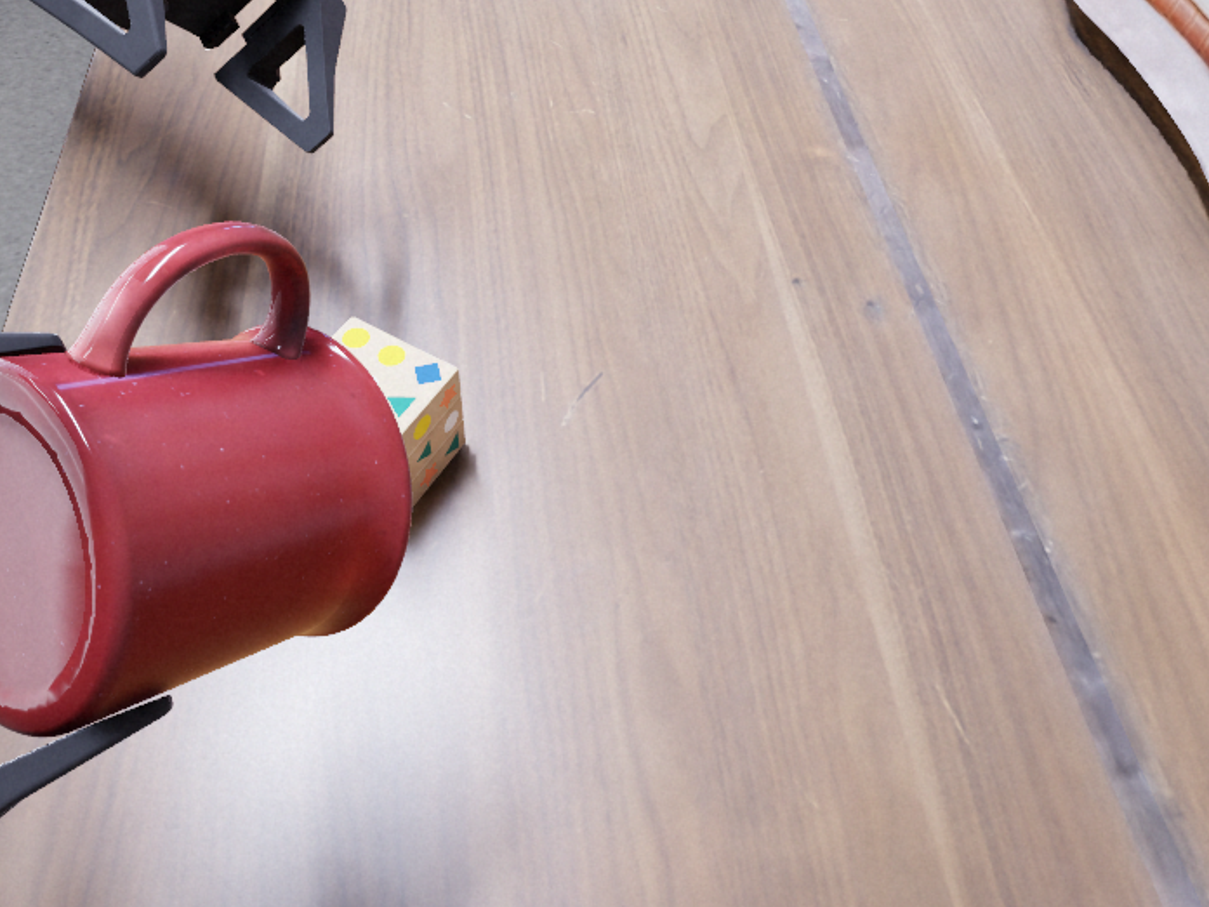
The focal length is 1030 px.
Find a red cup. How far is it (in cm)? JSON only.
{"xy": [82, 470], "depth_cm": 20.2}
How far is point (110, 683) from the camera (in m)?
0.207
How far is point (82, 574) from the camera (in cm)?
20.7
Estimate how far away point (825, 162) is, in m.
0.648
